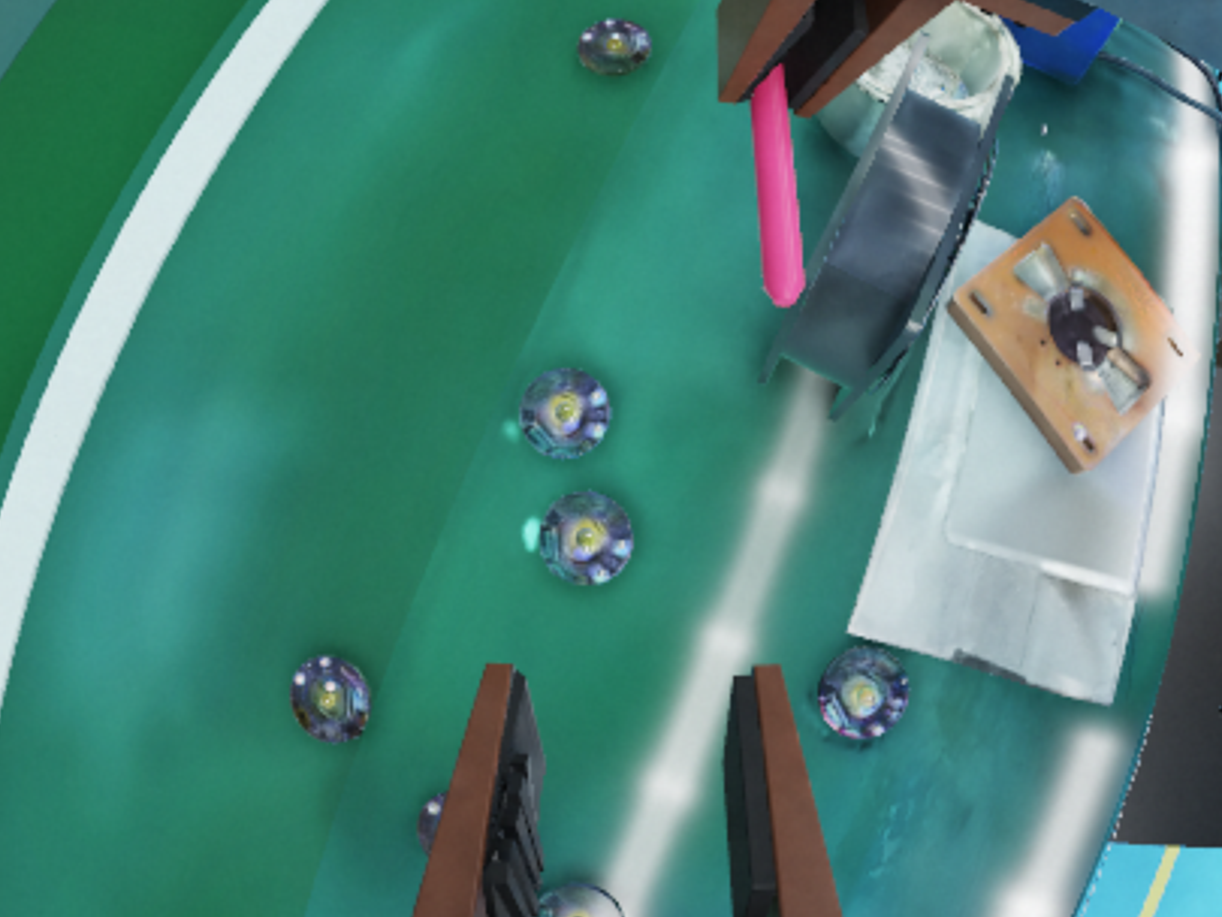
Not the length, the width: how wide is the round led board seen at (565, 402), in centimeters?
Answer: 4.0 cm
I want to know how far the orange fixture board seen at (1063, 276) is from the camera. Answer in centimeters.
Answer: 33.8 cm
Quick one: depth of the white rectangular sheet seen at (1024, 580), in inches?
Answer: 12.4 in
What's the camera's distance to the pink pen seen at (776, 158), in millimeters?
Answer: 154 mm
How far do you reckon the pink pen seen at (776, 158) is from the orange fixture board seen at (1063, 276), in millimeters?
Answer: 256 mm
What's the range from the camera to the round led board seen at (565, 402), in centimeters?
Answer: 33.4 cm
